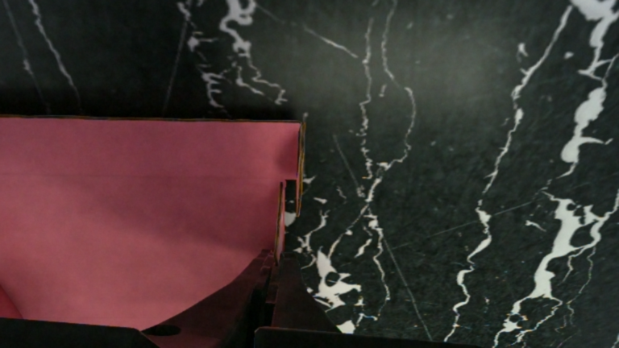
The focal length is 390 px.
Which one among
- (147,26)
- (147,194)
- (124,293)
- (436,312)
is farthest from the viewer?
(436,312)

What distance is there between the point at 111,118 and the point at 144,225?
46 mm

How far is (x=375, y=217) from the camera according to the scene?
15.4cm

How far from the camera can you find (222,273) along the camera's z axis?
15.9 centimetres

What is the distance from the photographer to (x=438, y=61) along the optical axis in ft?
0.39

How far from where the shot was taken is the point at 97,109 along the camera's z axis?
0.12 m

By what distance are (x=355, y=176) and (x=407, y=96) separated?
0.03 metres

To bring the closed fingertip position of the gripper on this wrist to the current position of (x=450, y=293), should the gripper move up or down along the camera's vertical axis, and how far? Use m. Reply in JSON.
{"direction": "down", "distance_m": 0.031}

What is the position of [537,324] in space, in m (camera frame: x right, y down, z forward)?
(0.118, 0.078, 0.203)

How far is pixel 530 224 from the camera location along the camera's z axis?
0.524 ft

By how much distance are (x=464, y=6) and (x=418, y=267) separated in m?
0.11

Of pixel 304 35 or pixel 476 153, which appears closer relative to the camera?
pixel 304 35

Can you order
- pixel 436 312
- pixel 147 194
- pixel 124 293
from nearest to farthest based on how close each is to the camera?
1. pixel 147 194
2. pixel 124 293
3. pixel 436 312

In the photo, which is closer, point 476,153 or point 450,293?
point 476,153

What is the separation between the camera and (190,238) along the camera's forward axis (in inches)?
5.77

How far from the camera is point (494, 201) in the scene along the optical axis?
15.2 cm

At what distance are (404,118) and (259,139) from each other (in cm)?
4.8

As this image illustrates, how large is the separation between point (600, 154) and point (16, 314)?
0.24 metres

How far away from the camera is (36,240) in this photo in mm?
145

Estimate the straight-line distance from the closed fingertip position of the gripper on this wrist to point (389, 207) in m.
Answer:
0.04

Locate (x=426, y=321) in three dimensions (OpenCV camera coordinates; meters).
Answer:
(0.059, 0.075, 0.198)

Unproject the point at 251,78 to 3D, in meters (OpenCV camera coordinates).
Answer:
(-0.018, -0.029, 0.119)

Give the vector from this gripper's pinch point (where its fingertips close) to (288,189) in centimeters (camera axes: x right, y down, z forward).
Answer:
(0.3, -1.9, 0.4)

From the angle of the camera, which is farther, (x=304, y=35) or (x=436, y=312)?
(x=436, y=312)

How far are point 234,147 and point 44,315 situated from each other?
0.13m

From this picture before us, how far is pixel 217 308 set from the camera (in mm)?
88

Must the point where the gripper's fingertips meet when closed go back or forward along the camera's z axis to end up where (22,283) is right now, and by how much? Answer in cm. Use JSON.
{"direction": "forward", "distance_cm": 1.9}
